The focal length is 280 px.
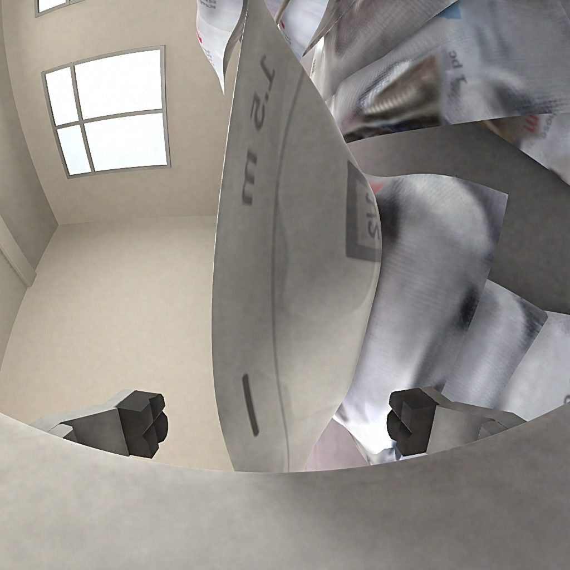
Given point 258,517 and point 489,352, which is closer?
point 258,517

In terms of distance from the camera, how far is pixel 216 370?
0.051 metres

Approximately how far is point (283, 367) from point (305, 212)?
1.83 inches

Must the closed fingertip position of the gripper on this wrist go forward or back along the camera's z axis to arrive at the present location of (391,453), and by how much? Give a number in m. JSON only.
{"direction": "forward", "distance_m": 0.036}

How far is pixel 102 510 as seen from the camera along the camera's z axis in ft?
0.072

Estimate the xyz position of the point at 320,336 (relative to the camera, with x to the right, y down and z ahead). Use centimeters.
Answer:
(1.2, 1.7, 9.0)

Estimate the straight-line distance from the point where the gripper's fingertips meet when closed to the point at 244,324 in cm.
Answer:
4.4

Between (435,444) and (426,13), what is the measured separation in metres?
0.169

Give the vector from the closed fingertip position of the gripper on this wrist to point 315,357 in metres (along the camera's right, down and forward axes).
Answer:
(0.013, -0.019, 0.005)

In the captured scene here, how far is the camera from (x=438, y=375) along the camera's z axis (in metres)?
0.092

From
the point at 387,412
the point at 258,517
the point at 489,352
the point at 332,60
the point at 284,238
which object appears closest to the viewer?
the point at 258,517

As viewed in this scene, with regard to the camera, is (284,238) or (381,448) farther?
(381,448)

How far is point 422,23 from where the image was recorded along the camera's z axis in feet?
0.248

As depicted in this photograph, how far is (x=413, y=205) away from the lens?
89 millimetres

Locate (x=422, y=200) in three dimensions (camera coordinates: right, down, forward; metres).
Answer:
(0.048, -0.029, 0.086)

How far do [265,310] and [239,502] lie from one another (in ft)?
0.152

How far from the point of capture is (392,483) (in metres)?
0.030

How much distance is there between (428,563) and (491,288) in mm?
108

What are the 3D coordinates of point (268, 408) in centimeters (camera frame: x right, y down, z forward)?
(-0.5, 3.8, 8.1)

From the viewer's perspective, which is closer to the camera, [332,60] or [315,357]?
[315,357]

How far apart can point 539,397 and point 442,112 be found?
0.455ft

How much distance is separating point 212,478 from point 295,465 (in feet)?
0.314

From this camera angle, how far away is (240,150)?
4.0cm

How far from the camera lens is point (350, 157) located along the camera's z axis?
0.077 m

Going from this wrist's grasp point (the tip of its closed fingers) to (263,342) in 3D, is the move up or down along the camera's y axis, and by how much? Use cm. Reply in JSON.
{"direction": "up", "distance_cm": 2.9}

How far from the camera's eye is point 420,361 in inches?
3.80

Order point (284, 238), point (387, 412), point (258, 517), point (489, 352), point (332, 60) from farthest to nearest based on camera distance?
point (332, 60) → point (387, 412) → point (489, 352) → point (284, 238) → point (258, 517)
